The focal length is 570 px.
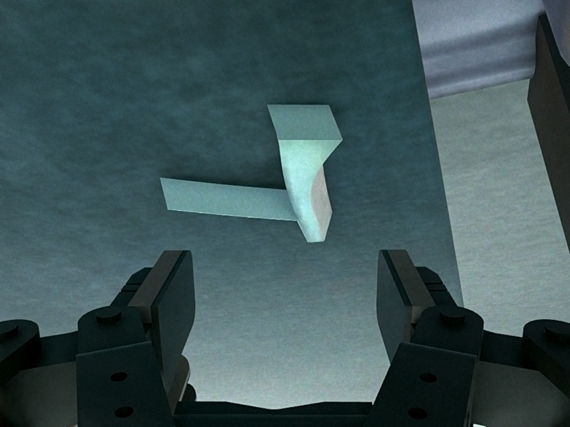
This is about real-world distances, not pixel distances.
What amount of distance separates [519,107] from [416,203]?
1181 millimetres

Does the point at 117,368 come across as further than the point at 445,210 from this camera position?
No

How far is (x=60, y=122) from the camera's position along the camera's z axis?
0.20 m

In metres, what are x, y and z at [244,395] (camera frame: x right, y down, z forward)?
(-0.044, 0.194, 0.606)

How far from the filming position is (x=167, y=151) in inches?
8.51

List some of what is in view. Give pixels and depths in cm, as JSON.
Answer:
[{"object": "pale bent strip", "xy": [253, 200], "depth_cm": 23.5}]

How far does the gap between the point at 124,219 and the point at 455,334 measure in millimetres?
191

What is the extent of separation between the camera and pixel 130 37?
0.545 ft

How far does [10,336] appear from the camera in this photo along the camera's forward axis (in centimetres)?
10.7

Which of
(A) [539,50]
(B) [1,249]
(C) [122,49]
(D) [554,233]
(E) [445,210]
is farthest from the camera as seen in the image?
(D) [554,233]

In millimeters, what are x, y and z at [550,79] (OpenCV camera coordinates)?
(276, -139, 590)

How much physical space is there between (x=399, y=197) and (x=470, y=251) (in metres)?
1.84

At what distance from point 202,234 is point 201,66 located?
0.12 meters

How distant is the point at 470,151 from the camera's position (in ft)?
4.78

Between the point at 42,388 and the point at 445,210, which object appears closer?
the point at 42,388

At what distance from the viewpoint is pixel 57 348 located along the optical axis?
0.11m

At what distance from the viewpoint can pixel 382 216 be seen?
26.2 centimetres

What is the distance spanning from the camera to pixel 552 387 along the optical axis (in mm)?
103
